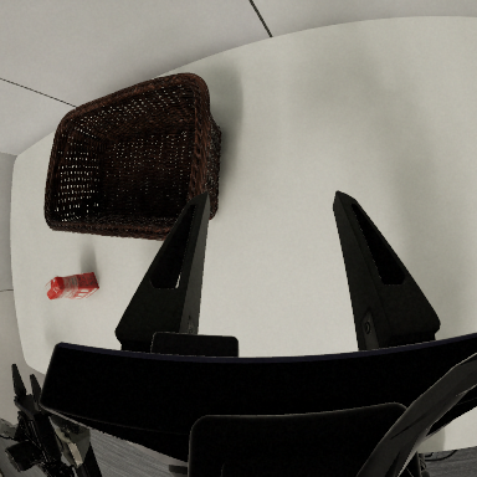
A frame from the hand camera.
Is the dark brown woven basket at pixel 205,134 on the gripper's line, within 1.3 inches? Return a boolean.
false

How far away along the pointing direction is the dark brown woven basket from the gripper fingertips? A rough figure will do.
7 inches

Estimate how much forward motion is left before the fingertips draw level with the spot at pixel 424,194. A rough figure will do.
6 inches

